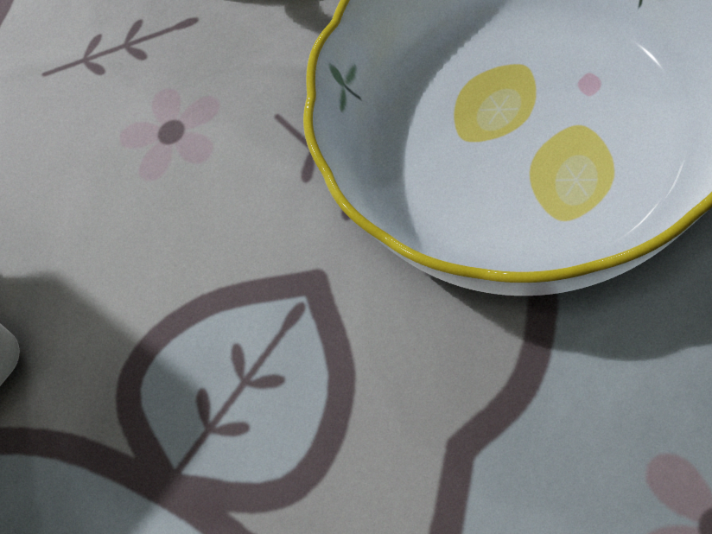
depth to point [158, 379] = 26cm
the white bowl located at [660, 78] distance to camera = 25cm
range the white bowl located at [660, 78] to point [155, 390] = 21cm
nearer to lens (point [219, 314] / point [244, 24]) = point [219, 314]
